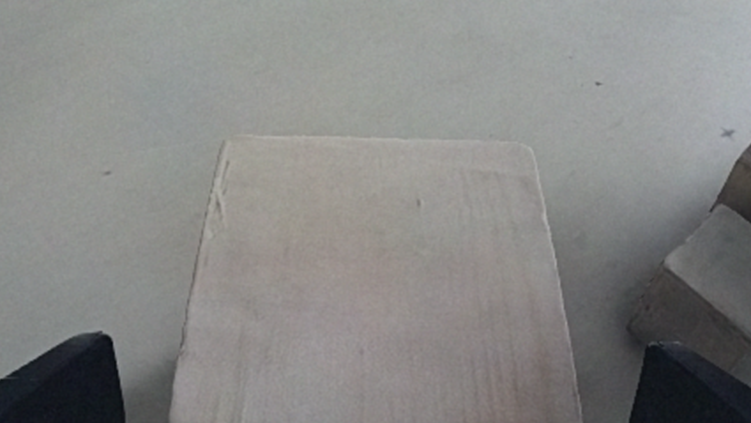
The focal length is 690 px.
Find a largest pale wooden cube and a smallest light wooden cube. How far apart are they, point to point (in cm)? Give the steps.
Largest pale wooden cube: at (403, 262), depth ~ 14.7 cm
Smallest light wooden cube: at (739, 299), depth ~ 18.7 cm
Difference in the image plane ~ 10.6 cm
Depth difference = 18.7 - 14.7 = 4.0 cm
Distance = sqrt(difference in the image plane**2 + depth difference**2) = sqrt(10.6**2 + 4.0**2) = 11.3 cm
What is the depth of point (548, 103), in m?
0.305
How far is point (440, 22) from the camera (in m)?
0.346
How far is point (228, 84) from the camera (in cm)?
31.0
